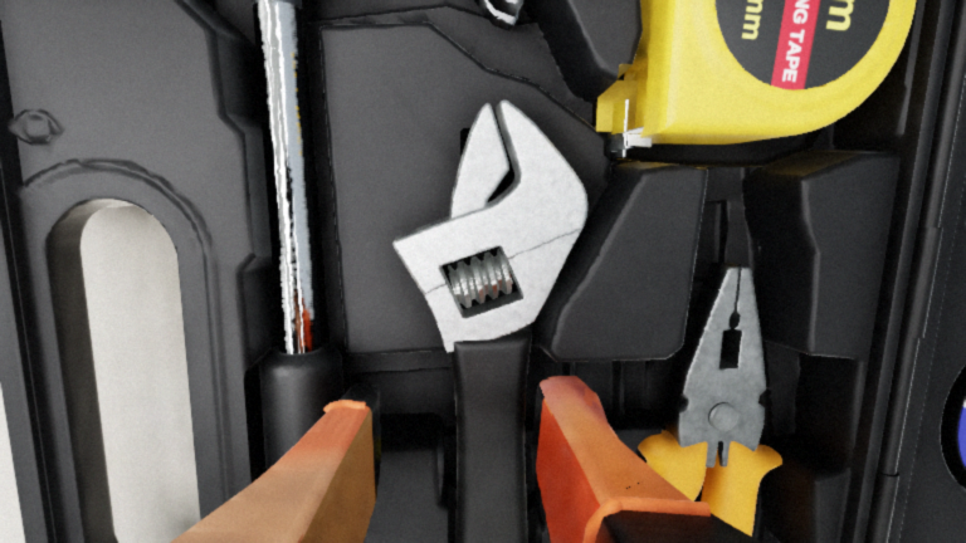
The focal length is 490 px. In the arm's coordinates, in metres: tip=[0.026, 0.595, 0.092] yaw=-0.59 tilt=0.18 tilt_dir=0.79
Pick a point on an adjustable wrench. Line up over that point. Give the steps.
Adjustable wrench: at (491, 293)
Going straight down, the gripper lands at: (458, 404)
Error right in the image: about 0.008 m
Error up in the image: about 0.028 m
Image right, in the arm's axes = (cos(yaw), sin(yaw)) = (cos(-0.59), sin(-0.59)) = (0.831, -0.556)
Image up, in the arm's axes = (-sin(yaw), cos(yaw)) = (0.556, 0.831)
Move = error right * image right + error up * image up = 0.008 * (0.831, -0.556) + 0.028 * (0.556, 0.831) = (0.022, 0.019) m
Goal = tip + move = (0.026, 0.595) + (0.022, 0.019) = (0.048, 0.614) m
Length of the move = sqrt(0.022^2 + 0.019^2) = 0.029 m
Already lined up (within 0.02 m)? 0.029 >= 0.02, so no
